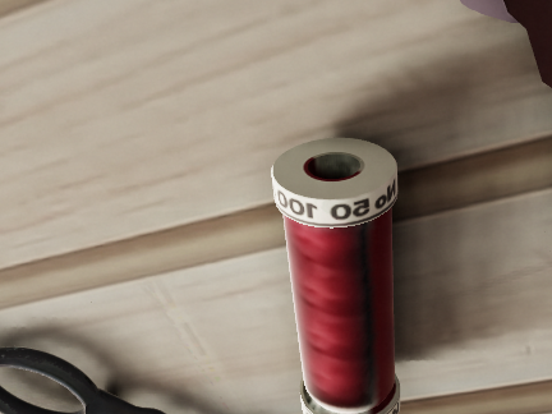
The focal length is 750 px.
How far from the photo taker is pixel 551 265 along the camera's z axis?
0.136 m

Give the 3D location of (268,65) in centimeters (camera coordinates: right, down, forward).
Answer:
(-0.1, -2.3, 12.7)

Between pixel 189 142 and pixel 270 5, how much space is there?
0.101 feet

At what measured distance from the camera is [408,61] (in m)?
0.121

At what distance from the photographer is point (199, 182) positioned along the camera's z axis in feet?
0.470

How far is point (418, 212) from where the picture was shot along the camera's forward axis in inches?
5.36

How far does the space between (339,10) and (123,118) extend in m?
0.045

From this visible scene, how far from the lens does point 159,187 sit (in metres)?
0.146

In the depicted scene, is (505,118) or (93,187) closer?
(505,118)

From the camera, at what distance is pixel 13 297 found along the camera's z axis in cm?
17.2

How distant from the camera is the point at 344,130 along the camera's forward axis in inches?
5.13

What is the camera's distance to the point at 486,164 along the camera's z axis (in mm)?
127

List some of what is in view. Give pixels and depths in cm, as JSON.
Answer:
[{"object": "red thread spool", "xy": [309, 184], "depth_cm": 11.9}]

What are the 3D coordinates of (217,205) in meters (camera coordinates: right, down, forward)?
(-0.011, 0.000, 0.145)

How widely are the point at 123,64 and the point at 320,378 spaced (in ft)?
0.218

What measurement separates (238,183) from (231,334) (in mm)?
39

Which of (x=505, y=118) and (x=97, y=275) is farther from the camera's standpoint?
(x=97, y=275)
